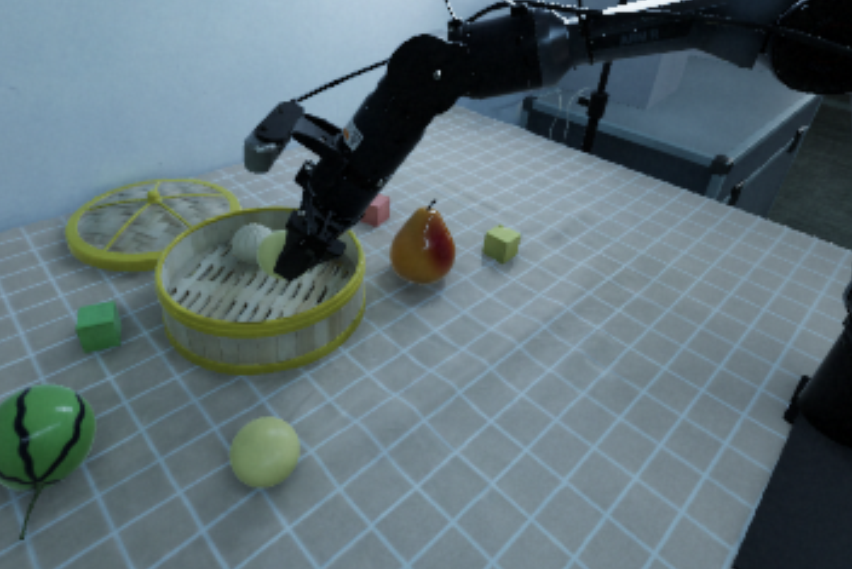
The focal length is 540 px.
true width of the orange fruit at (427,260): 7.9 centimeters
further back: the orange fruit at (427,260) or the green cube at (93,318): the orange fruit
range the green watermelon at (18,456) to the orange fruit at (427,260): 40.8 centimeters
